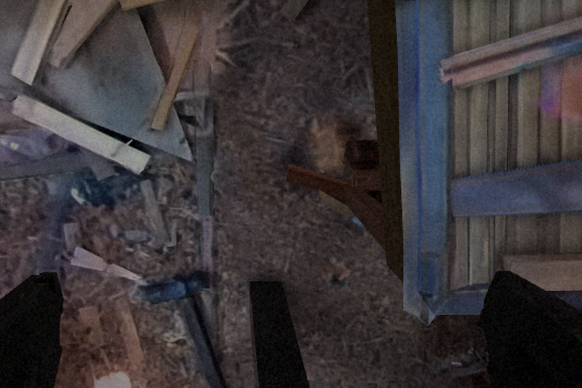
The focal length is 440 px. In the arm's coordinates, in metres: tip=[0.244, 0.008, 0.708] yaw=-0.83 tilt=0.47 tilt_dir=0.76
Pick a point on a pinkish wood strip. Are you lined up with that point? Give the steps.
Pinkish wood strip: pixel (467, 71)
Where the gripper would land: (239, 125)
Gap right in the picture ≈ 0.183 m
Gap up in the picture ≈ 0.065 m
Picture right, in the arm's axes = (cos(yaw), sin(yaw)) = (cos(-0.83), sin(-0.83)) = (0.675, -0.738)
Picture up, in the arm's axes = (-sin(yaw), cos(yaw)) = (0.738, 0.675)
Move = gap right * picture right + gap up * picture up = 0.183 * (0.675, -0.738) + 0.065 * (0.738, 0.675) = (0.171, -0.091) m
New position = tip + move = (0.244, 0.008) + (0.171, -0.091) = (0.415, -0.083) m
Length of the move = sqrt(0.171^2 + (-0.091)^2) = 0.194 m
Lined up (within 0.02 m)? 0.194 >= 0.02, so no
